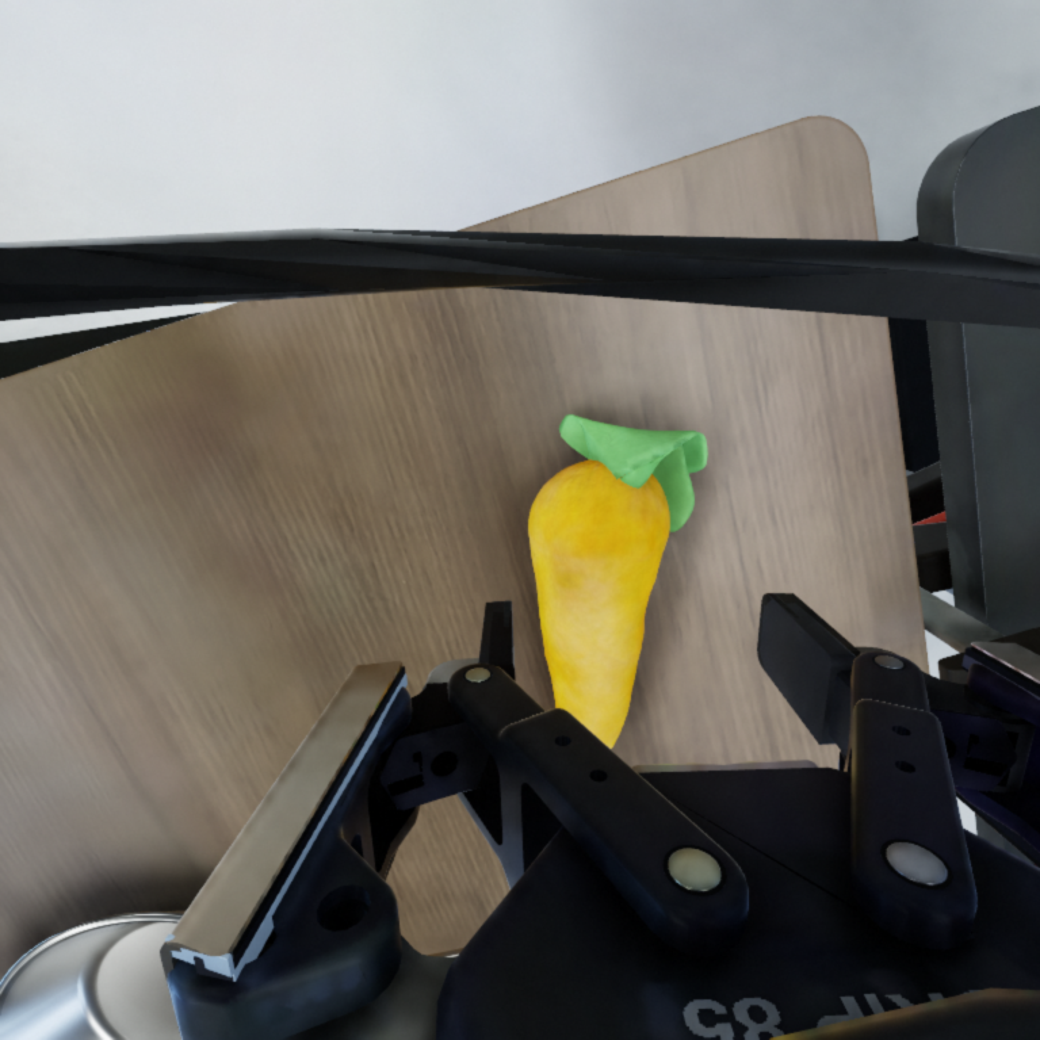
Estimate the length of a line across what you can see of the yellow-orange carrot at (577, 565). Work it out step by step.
Physical size: about 3.8 cm
Opposite edges: (531, 550), (651, 589)
Size in the image = sqrt((651 - 531)^2 + (589 - 550)^2) = 126 px
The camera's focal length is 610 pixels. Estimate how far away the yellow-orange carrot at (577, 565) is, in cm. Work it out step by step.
Depth = focal length * physical size / size in the image = 610 * 3.8 / 126 = 18.4 cm
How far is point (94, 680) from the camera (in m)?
0.220
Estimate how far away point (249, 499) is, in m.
0.203
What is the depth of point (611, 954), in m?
0.067
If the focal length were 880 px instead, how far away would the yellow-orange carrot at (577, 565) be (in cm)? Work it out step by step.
Depth = focal length * physical size / size in the image = 880 * 3.8 / 126 = 26.5 cm
